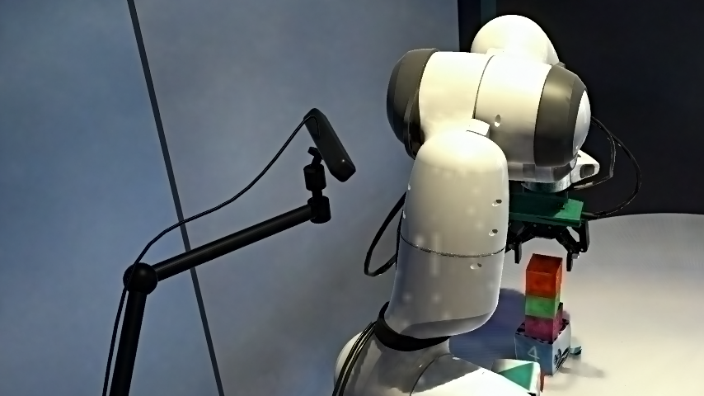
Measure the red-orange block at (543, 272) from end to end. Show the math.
Physical size ≈ 7.4 cm
Edge pixels: (540, 296), (546, 255)
Size in the image = sqrt((546 - 540)^2 + (296 - 255)^2) = 41 px
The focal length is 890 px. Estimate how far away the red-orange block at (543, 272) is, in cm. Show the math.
Distance = focal length * physical size / size in the image = 890 * 7.4 / 41 = 160.6 cm
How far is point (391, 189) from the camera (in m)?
2.393
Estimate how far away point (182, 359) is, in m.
1.983
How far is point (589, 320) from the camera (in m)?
1.804
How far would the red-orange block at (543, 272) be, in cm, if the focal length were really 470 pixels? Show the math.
Distance = focal length * physical size / size in the image = 470 * 7.4 / 41 = 84.8 cm
